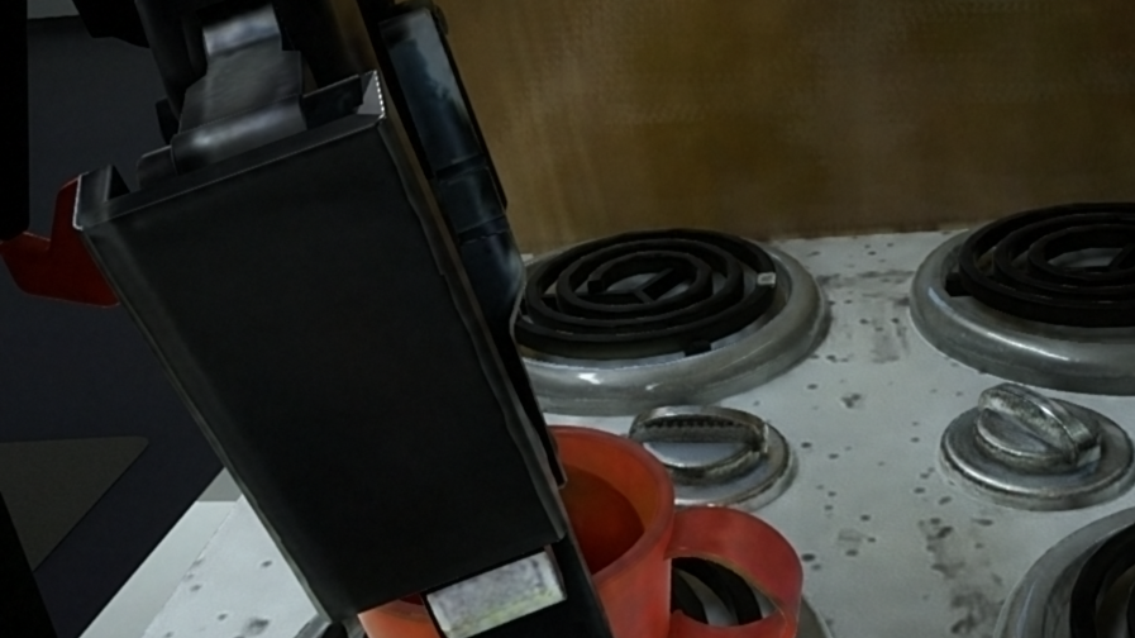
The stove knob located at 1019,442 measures 0.023 m across.
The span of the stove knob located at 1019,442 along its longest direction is 0.036 m.
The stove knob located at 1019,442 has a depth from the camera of 0.354 m.
